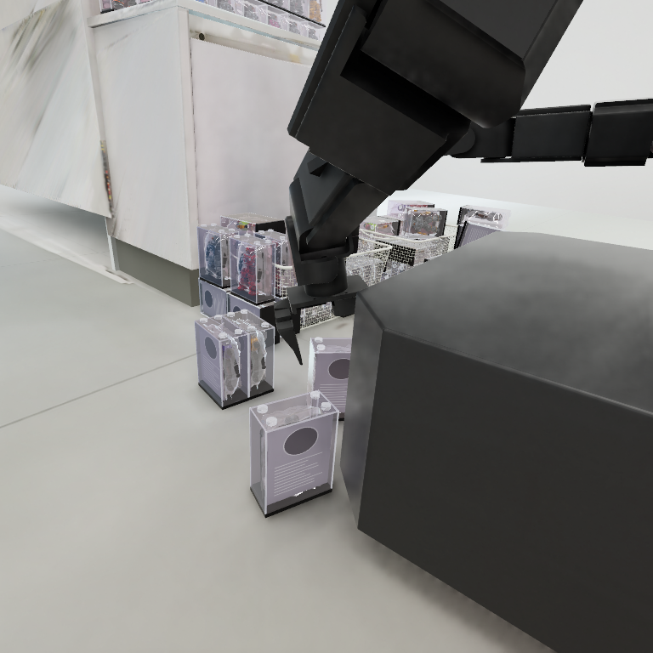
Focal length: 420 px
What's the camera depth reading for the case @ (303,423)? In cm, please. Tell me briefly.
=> I'd say 43.0 centimeters.
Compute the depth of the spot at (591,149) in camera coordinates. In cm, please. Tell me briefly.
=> 61.1 centimeters from the camera.
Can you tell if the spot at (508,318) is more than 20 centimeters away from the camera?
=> Yes.
